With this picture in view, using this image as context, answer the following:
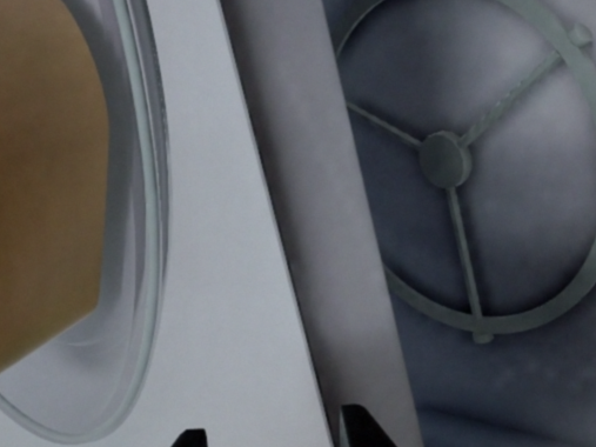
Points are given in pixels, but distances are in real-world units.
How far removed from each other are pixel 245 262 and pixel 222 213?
11mm

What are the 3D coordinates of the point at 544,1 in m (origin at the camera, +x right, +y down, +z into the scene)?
(0.102, -0.092, 0.334)

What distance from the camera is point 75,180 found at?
6.86 inches

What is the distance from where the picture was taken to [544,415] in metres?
0.396

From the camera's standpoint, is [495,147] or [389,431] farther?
[495,147]

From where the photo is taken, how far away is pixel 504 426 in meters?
0.419

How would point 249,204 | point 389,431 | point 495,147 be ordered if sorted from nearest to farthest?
point 249,204 → point 389,431 → point 495,147

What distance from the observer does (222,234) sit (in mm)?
170

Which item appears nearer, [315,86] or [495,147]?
[315,86]

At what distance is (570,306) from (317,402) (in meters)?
0.234

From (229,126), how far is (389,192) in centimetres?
28.7

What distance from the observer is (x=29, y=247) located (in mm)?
175

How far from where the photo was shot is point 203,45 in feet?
0.502

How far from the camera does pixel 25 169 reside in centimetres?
16.1

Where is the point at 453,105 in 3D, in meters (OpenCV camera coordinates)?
(0.074, -0.056, 0.385)

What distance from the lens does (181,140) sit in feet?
0.556

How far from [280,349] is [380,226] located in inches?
11.35
